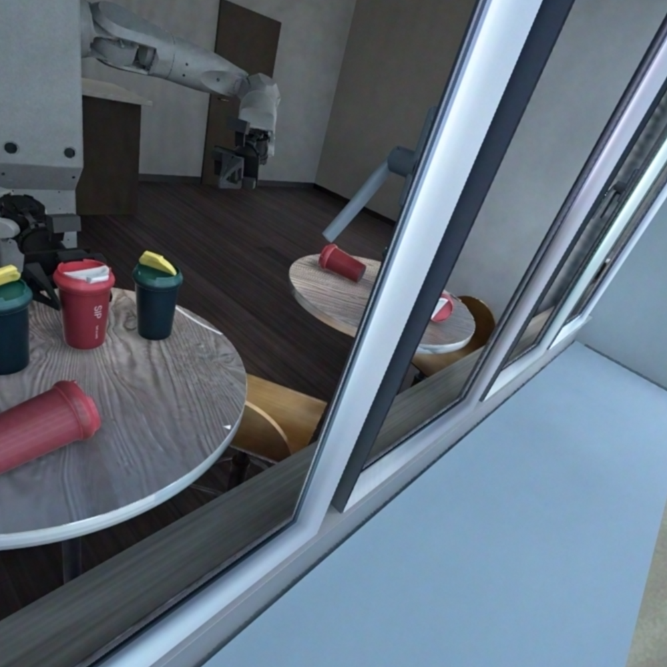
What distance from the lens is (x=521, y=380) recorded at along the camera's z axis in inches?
57.38

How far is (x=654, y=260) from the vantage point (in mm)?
1748

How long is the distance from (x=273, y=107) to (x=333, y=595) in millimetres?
1189

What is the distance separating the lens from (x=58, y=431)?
0.541 meters

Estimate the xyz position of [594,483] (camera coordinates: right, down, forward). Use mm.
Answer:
(689, 397, 1151)

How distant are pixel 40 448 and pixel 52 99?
854 millimetres

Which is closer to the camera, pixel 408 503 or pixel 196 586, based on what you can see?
pixel 196 586

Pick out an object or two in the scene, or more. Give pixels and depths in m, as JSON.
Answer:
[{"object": "red cup", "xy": [81, 313], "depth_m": 0.701}, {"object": "dark blue cup", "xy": [151, 277], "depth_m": 0.770}]

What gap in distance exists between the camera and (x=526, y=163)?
172.0 cm

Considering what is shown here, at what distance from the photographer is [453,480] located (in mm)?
1013

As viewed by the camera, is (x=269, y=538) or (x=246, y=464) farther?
(x=246, y=464)

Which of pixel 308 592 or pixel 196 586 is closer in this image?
pixel 196 586

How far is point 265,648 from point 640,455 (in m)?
1.254

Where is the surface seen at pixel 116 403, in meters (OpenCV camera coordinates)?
(-0.337, 0.109, 0.676)

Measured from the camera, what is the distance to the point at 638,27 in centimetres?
142.0

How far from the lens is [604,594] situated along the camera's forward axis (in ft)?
2.838

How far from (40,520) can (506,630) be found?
739mm

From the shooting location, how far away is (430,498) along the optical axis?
3.110 feet
